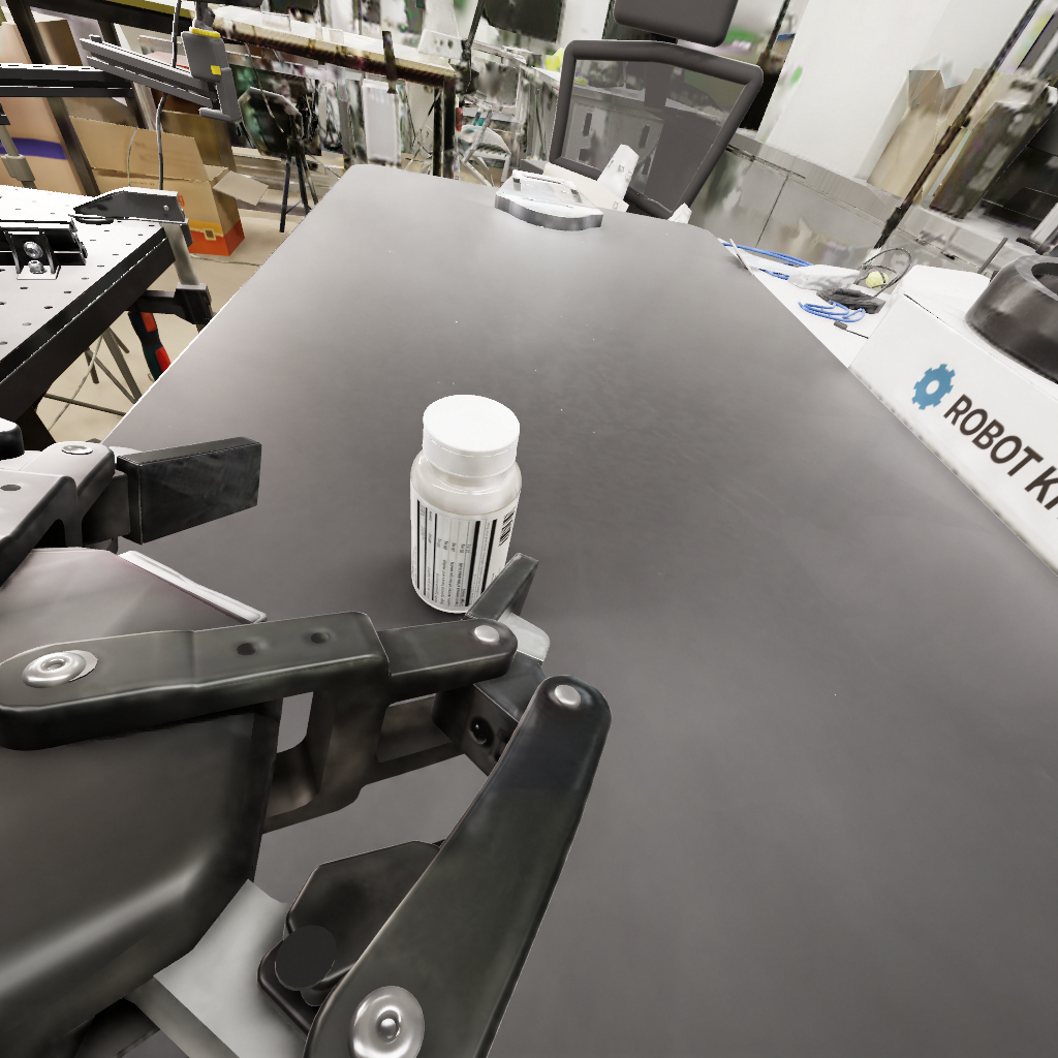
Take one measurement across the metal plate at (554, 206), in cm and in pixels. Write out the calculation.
True span ≈ 18.5 cm
Edge pixels: (497, 191), (603, 214)
Span in pixels = √((603 − 497)² + (214 − 191)²) = 108 px
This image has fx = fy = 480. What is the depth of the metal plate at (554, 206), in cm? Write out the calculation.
Distance from the camera = focal length × true span ÷ span in pixels = 480 × 18.5 ÷ 108 = 82.2 cm
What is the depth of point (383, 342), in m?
0.441
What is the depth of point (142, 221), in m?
0.521
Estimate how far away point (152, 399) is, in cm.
33.4
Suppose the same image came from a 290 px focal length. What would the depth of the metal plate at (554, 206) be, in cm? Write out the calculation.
Distance from the camera = focal length × true span ÷ span in pixels = 290 × 18.5 ÷ 108 = 49.7 cm
